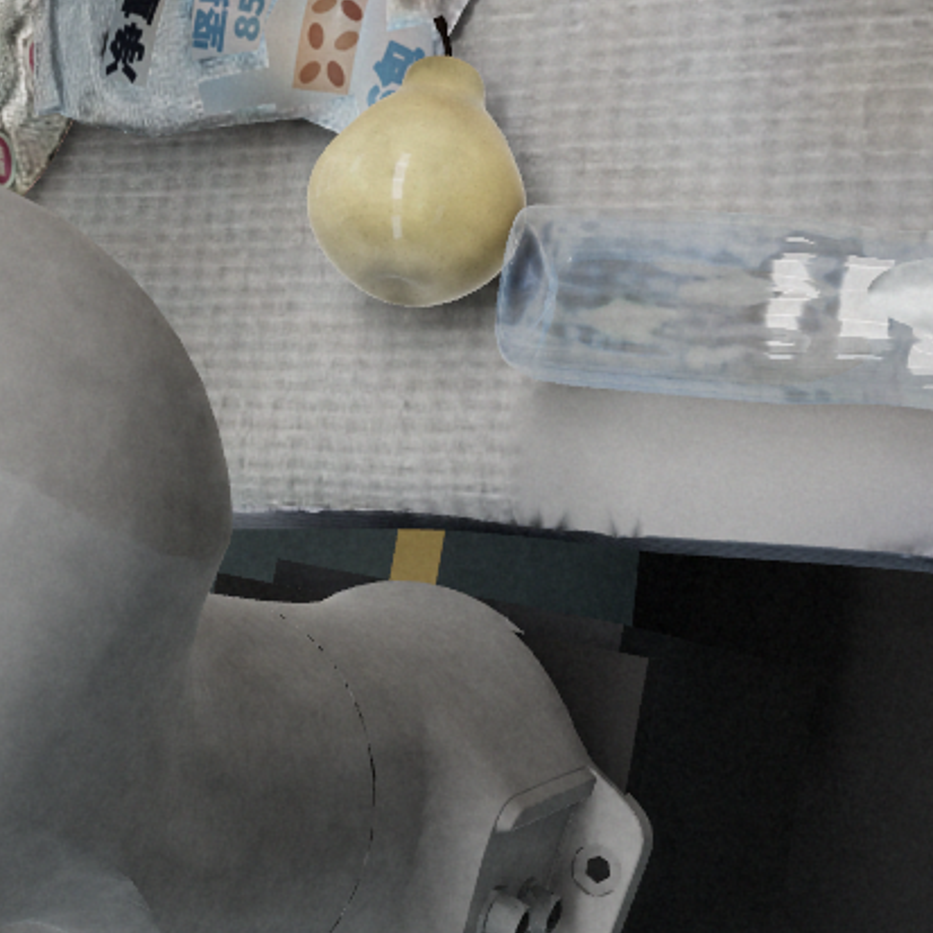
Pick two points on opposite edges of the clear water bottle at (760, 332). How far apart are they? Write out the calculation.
Real span ≈ 6.1 cm
Edges: (756, 401), (769, 215)
Span in pixels = √((769 − 756)² + (401 − 215)²) = 186 px
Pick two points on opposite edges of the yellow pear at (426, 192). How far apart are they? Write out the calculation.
Real span ≈ 7.6 cm
Edges: (351, 282), (490, 117)
Span in pixels = √((490 − 351)² + (282 − 117)²) = 216 px
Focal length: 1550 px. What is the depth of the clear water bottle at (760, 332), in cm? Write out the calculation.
Depth = focal length × real span / span in pixels = 1550 × 6.1 / 186 = 50.8 cm
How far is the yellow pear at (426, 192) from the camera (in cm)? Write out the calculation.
Depth = focal length × real span / span in pixels = 1550 × 7.6 / 216 = 54.5 cm
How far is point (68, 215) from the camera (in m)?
0.682
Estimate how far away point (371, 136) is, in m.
0.534
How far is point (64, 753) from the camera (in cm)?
23.1
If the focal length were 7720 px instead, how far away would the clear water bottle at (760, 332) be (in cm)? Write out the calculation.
Depth = focal length × real span / span in pixels = 7720 × 6.1 / 186 = 253.2 cm
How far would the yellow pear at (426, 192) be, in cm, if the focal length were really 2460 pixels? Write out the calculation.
Depth = focal length × real span / span in pixels = 2460 × 7.6 / 216 = 86.6 cm
